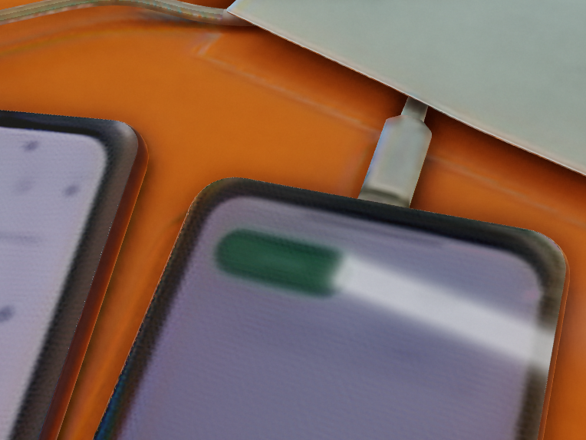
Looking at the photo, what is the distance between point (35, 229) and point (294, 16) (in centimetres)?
8.0

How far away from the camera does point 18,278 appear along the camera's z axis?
0.181 m

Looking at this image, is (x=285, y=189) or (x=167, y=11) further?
(x=167, y=11)

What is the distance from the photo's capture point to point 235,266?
0.174 meters

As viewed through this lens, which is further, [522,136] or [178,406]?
[522,136]

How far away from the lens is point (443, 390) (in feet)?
0.512

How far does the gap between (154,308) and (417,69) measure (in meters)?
0.081

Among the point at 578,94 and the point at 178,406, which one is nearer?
the point at 178,406

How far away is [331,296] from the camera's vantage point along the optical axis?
0.552ft

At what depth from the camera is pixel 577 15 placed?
7.76 inches

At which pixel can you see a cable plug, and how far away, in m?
(402, 131), 0.189 m

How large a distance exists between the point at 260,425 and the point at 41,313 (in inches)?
2.12

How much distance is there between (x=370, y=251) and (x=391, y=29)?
0.198 feet

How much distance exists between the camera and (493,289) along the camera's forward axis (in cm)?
16.5

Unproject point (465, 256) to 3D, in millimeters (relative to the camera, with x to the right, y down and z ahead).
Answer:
(35, 7, 169)

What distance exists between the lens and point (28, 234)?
0.187 m

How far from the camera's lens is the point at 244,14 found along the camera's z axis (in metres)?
0.208

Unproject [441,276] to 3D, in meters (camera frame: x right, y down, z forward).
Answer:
(0.030, 0.011, 0.168)
